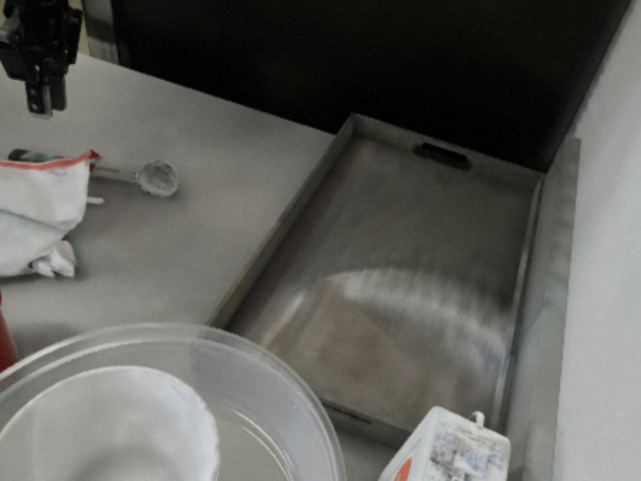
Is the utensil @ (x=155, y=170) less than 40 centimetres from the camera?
Nope.
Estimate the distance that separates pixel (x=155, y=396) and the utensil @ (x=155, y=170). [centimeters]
Approx. 33.0 centimetres.
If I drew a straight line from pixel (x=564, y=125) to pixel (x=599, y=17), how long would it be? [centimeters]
Approx. 14.0 centimetres.
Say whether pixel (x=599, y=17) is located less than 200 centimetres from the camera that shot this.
Yep.
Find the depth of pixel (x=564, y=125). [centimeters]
Approx. 74.2 centimetres.
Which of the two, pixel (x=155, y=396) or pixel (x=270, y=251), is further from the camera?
Pixel (x=270, y=251).
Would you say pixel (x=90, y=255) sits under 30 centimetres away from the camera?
Nope.
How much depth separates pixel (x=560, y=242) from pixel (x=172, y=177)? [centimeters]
Approx. 11.3 centimetres.
